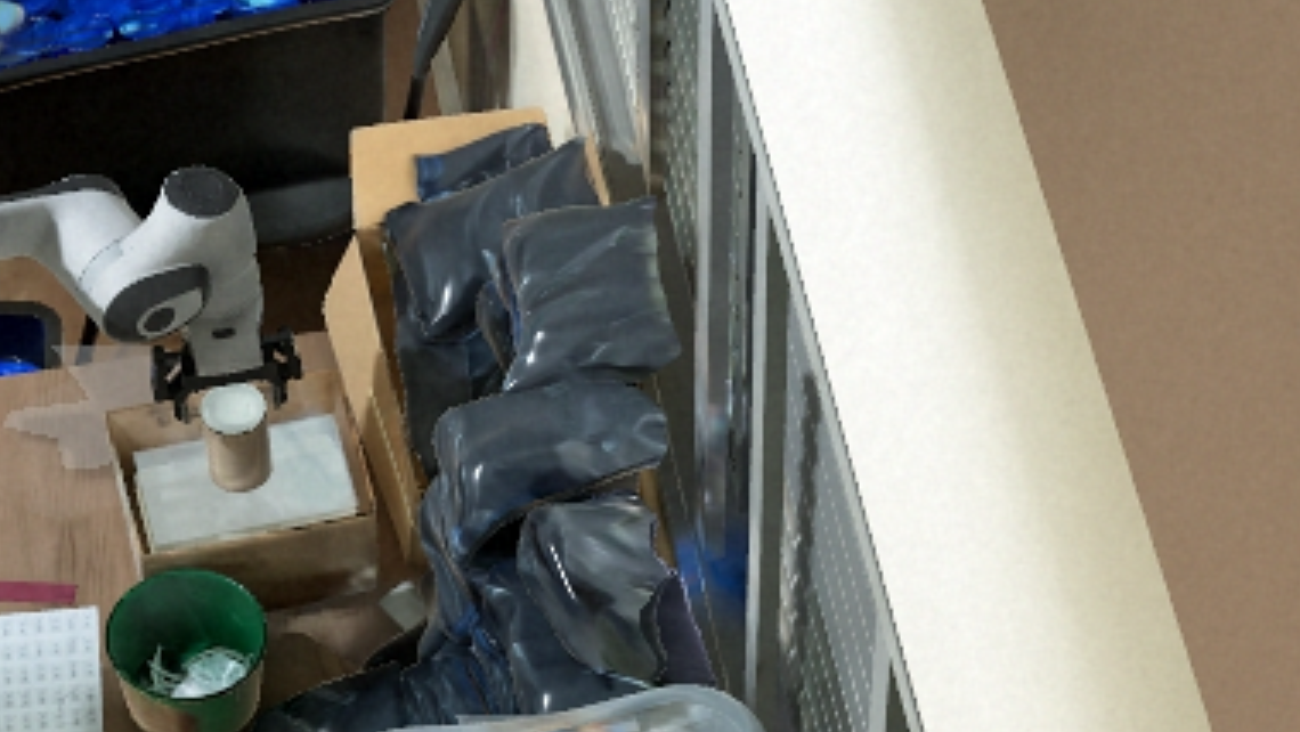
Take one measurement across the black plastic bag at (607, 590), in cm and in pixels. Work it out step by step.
Physical size ~ 12.3 cm
Opposite edges: (541, 605), (669, 578)
Size in pixels = sqrt((669 - 541)**2 + (605 - 578)**2) = 131 px
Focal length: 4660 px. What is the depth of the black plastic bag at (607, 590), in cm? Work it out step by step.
Depth = focal length * physical size / size in pixels = 4660 * 12.3 / 131 = 437.5 cm
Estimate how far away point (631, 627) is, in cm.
430.7
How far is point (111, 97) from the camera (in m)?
5.334
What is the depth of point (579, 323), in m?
4.497
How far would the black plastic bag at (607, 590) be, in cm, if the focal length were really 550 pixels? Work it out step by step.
Depth = focal length * physical size / size in pixels = 550 * 12.3 / 131 = 51.6 cm
